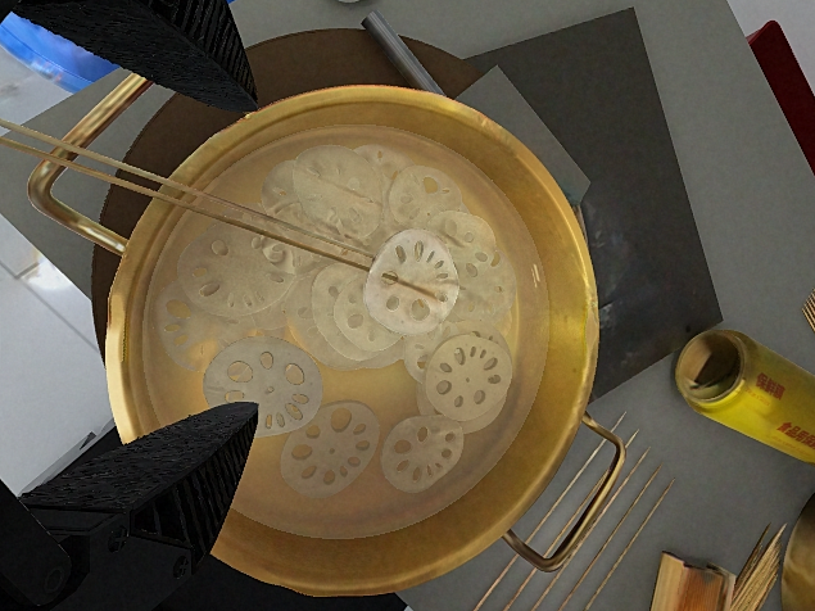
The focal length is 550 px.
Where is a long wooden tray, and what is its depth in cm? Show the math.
Pixel: (675, 598)
Opposite edges: (653, 594), (730, 610)
Size in the image = sqrt((730 - 653)^2 + (610 - 594)^2) = 79 px
Real size ≈ 9.5 cm
Distance = focal length * real size / size in the image = 550 * 9.5 / 79 = 66.1 cm
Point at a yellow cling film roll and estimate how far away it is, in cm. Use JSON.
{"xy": [784, 403], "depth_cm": 61.3}
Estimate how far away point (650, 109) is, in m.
0.650
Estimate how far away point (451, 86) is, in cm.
46.4
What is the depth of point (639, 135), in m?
0.642
